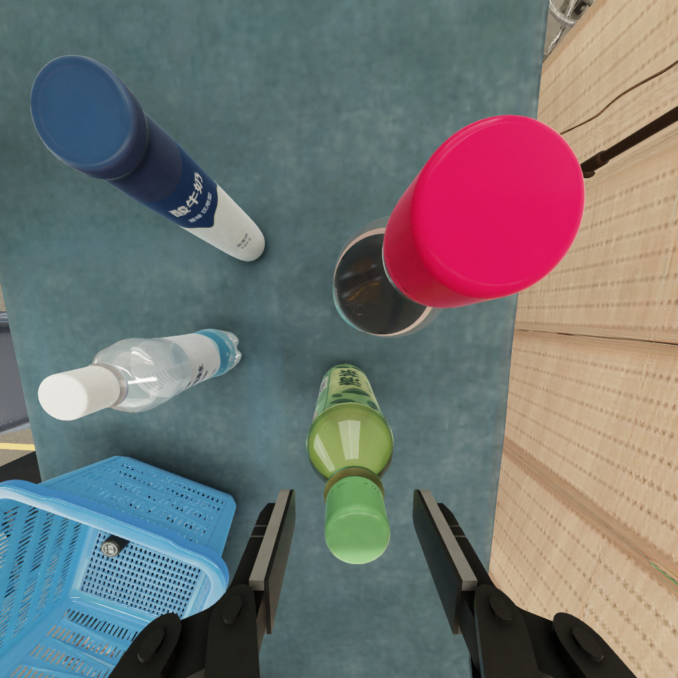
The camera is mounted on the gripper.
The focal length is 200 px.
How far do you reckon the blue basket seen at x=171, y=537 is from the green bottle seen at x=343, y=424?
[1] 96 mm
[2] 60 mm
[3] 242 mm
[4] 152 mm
[3] 242 mm
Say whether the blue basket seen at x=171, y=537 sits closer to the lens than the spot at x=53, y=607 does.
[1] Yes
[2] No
[1] Yes
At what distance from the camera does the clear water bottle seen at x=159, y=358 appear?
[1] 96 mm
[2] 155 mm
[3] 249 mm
[2] 155 mm
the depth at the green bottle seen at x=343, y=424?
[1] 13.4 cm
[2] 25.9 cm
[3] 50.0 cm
[1] 13.4 cm
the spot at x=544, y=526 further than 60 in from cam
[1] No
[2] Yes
[1] No
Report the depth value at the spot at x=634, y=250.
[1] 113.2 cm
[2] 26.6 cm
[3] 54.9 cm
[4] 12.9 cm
[3] 54.9 cm
